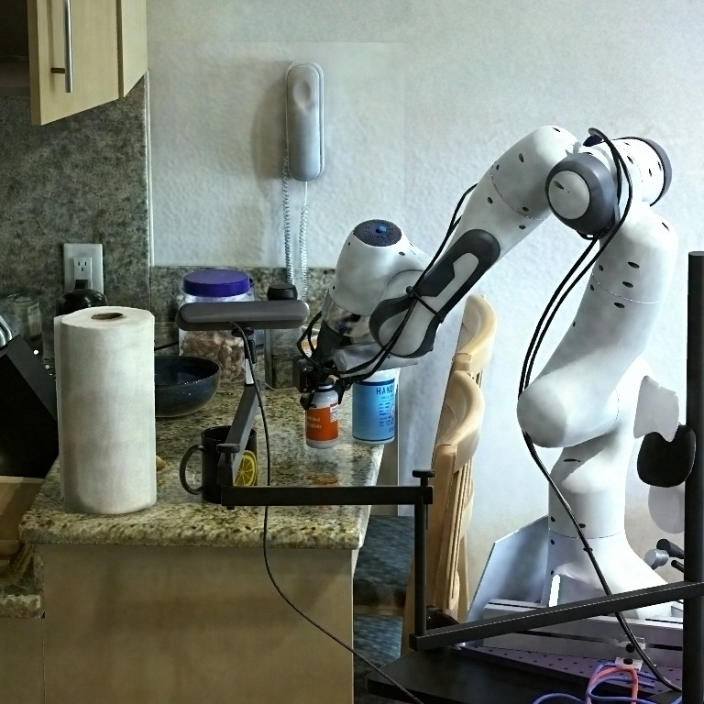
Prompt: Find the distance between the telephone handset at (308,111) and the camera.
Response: 5.03 m

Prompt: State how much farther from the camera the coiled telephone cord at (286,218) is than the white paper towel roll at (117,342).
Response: 1.08 m

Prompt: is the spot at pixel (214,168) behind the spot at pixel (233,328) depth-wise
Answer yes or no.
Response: Yes

